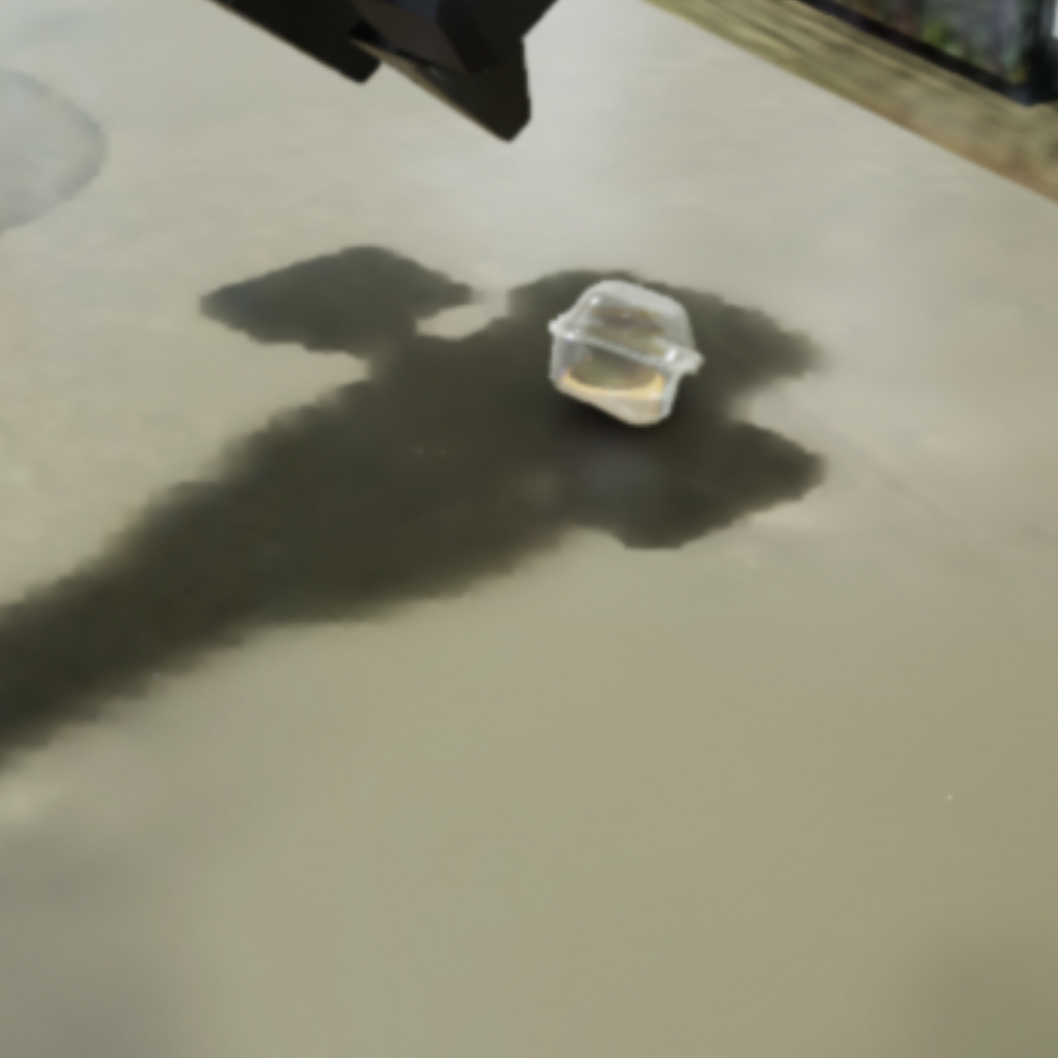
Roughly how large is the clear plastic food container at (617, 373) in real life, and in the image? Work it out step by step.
Real size: about 3.9 cm
Edges: (558, 318), (680, 374)
Size in pixels = sqrt((680 - 558)^2 + (374 - 318)^2) = 134 px
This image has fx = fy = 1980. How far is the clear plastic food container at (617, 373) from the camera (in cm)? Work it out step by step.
Depth = focal length * real size / size in pixels = 1980 * 3.9 / 134 = 57.6 cm
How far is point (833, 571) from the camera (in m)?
0.512
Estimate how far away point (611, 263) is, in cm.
67.2
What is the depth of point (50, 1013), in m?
0.370
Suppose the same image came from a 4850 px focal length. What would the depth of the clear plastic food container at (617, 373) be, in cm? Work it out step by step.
Depth = focal length * real size / size in pixels = 4850 * 3.9 / 134 = 141.2 cm
